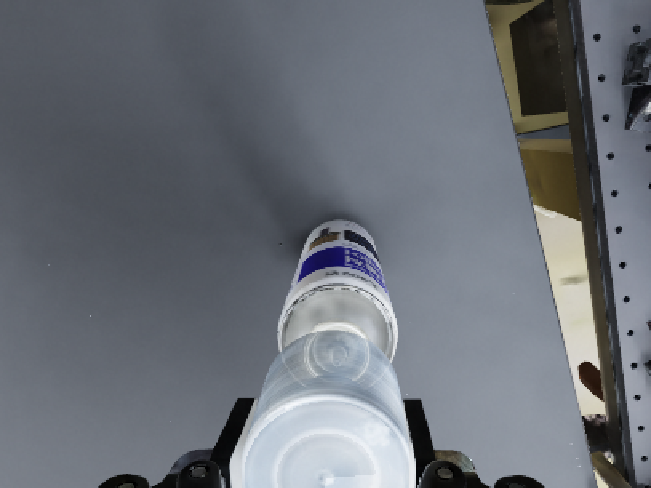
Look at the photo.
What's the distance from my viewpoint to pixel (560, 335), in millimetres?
402 millimetres
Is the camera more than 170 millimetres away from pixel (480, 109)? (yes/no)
yes
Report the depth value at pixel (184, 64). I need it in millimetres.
362 millimetres
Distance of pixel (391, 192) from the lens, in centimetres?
37.9 centimetres
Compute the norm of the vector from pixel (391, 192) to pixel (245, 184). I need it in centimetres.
11.9 centimetres
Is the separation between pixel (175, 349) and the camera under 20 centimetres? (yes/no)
no
